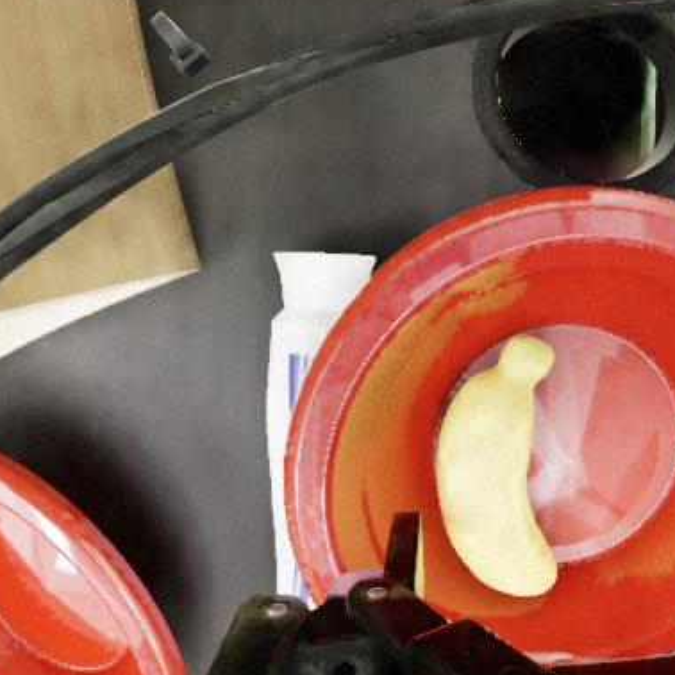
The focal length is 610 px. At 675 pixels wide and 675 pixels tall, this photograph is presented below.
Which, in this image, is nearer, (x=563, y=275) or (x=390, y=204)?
(x=563, y=275)

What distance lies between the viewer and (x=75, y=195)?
0.076m

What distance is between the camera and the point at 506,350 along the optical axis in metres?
0.181

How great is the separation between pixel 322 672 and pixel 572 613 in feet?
0.420

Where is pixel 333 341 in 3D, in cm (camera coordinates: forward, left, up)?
(15.6, 0.1, -0.1)

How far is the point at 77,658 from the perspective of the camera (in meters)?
0.254

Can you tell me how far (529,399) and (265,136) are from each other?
0.405 ft

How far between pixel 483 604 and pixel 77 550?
14.1 cm

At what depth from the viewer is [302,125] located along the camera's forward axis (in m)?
0.199

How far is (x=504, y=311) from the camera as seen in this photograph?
0.180 m

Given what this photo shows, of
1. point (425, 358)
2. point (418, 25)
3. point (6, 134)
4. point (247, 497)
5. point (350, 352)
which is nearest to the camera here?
point (418, 25)

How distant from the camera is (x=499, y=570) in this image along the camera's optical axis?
185 mm

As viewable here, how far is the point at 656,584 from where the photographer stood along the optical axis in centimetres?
18.3

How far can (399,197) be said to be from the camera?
0.647 ft

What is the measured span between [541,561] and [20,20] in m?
0.224

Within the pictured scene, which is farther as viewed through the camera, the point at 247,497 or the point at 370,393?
the point at 247,497

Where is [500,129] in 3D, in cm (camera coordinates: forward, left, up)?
(18.8, -5.0, 6.9)

